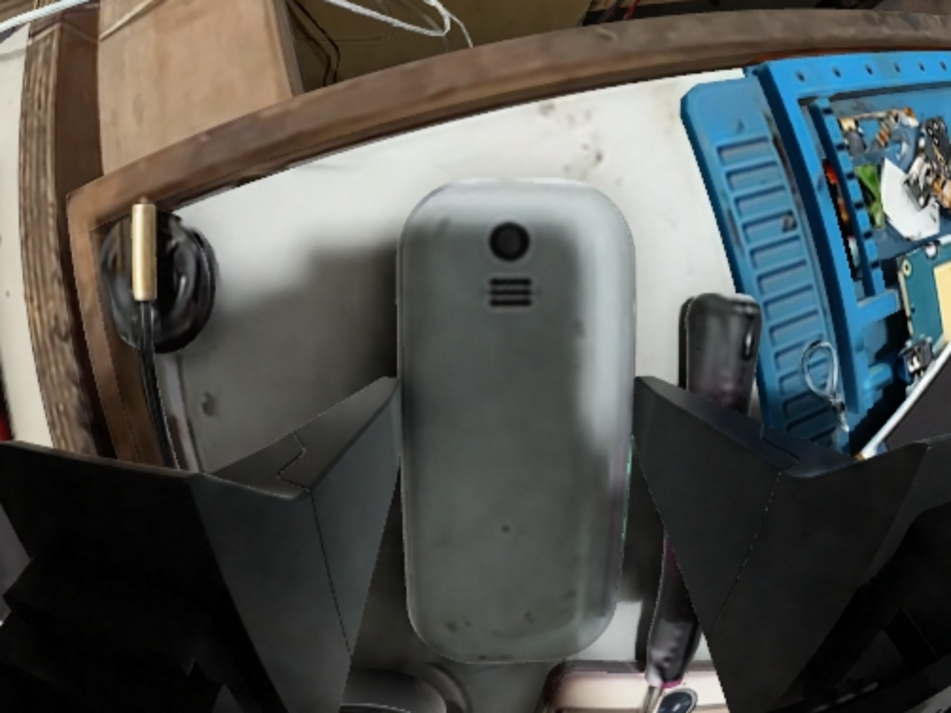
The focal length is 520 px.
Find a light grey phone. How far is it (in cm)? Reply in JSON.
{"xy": [477, 551], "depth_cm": 10.3}
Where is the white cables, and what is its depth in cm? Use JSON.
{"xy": [48, 10], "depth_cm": 10.9}
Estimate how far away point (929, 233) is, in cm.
11.3
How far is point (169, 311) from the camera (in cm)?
11.5
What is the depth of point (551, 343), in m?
0.103
